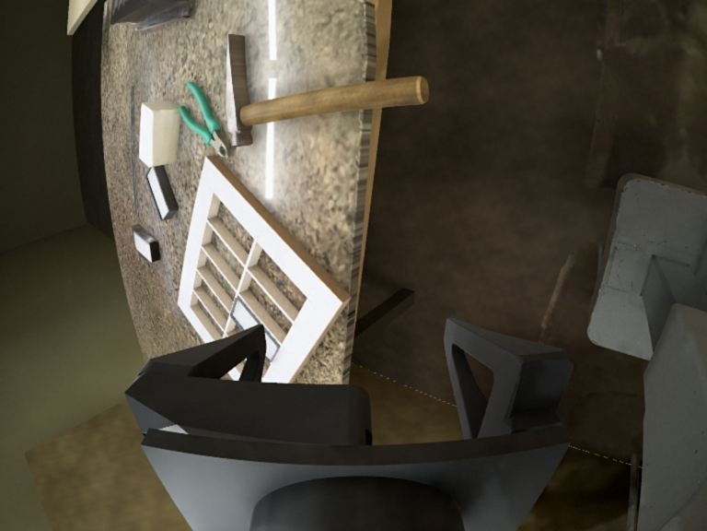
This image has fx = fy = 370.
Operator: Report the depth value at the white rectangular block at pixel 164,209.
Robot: about 620mm
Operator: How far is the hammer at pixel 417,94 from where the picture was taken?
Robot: about 281mm
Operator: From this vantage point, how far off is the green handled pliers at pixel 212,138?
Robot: about 478mm
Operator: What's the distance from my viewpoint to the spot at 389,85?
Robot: about 291mm
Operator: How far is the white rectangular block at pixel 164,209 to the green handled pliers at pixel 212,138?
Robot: about 223mm
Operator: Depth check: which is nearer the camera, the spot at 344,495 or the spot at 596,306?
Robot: the spot at 344,495
